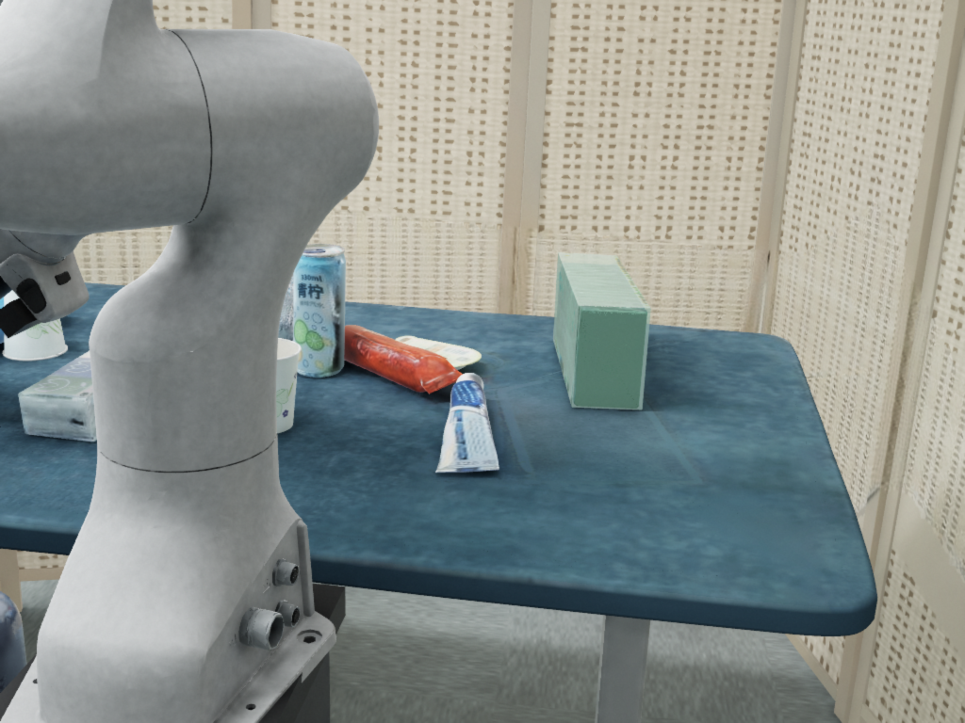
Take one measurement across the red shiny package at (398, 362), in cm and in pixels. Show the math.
Actual span ≈ 4.7 cm
Opposite edges: (392, 381), (406, 343)
Span in the image = √((406 − 392)² + (381 − 343)²) = 40 px
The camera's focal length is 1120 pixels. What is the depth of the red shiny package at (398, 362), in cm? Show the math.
Depth = focal length × actual span ÷ span in the image = 1120 × 4.7 ÷ 40 = 131.6 cm
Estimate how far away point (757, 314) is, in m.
2.182
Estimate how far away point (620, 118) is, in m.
2.051
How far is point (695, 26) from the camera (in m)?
2.001
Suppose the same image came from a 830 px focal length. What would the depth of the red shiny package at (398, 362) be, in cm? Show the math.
Depth = focal length × actual span ÷ span in the image = 830 × 4.7 ÷ 40 = 97.5 cm
